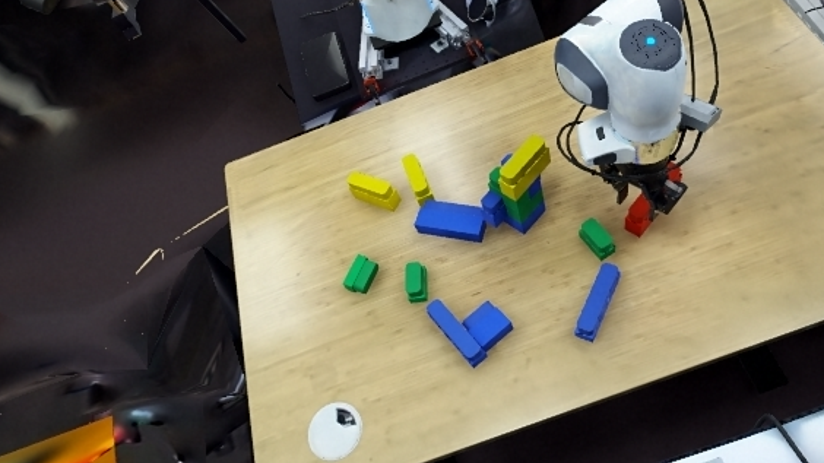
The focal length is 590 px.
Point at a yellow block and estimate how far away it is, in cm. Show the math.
Location: (364, 187)
Edges: (347, 182), (401, 201)
Size in the image = √((401 − 347)² + (201 − 182)²) = 57 px
True size ≈ 10.9 cm
Distance = focal length × true size ÷ size in the image = 590 × 10.9 ÷ 57 = 112.8 cm
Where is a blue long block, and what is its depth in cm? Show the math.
Location: (465, 221)
Edges: (418, 215), (486, 225)
Size in the image = √((486 − 418)² + (225 − 215)²) = 69 px
True size ≈ 13.1 cm
Distance = focal length × true size ÷ size in the image = 590 × 13.1 ÷ 69 = 112.0 cm
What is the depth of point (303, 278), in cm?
113.7
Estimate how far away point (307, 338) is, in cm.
107.4
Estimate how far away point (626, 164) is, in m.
0.83
